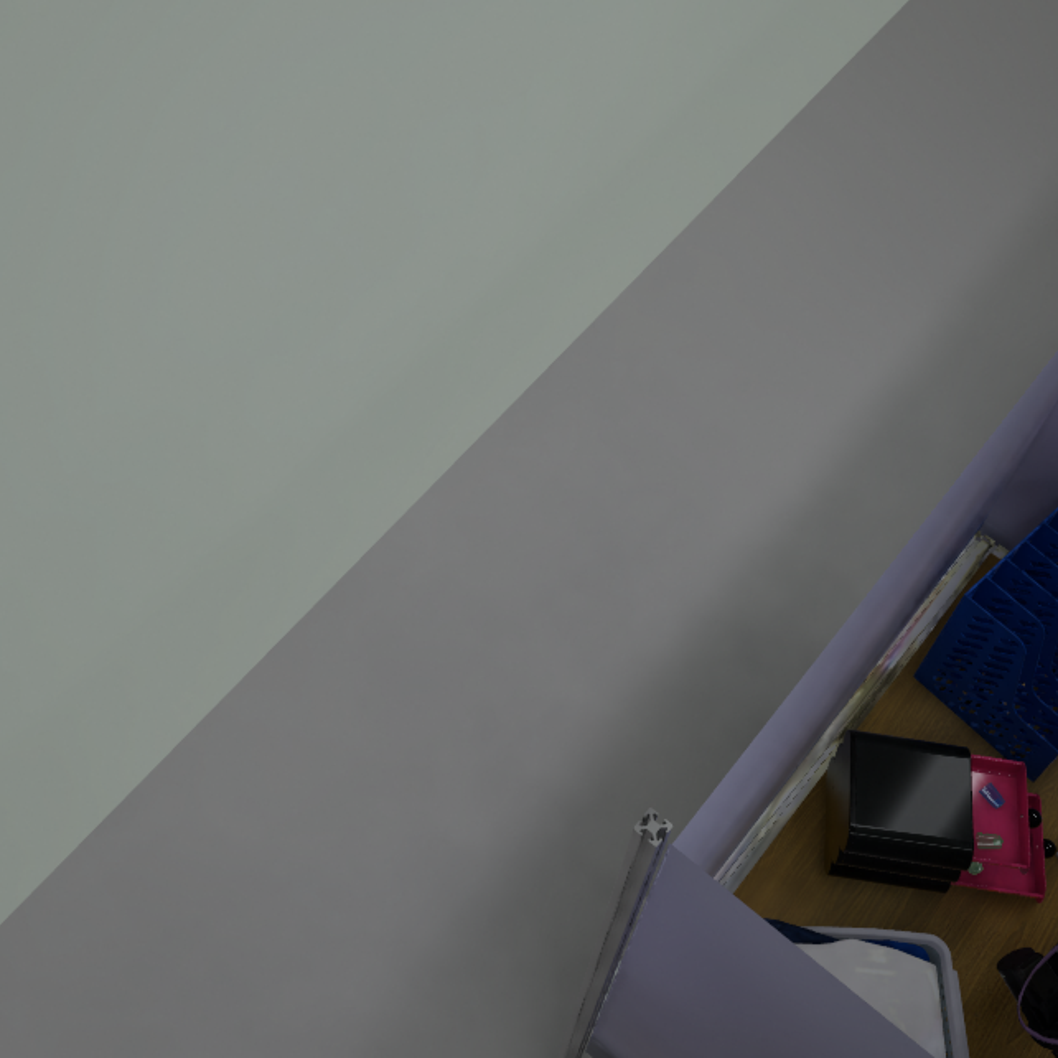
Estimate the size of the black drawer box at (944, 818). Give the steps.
True span ≈ 36.2 cm
Edges: (825, 800), (1042, 834)
Apparent span = √((1042 - 825)² + (834 - 800)²) = 220 px
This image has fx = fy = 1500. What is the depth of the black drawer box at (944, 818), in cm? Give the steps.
Distance = focal length × true span / apparent span = 1500 × 36.2 / 220 = 246.8 cm
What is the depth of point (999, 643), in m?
2.40
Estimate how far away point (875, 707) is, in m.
2.61
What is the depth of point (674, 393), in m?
3.91
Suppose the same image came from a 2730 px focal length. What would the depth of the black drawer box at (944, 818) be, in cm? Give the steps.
Distance = focal length × true span / apparent span = 2730 × 36.2 / 220 = 449.2 cm
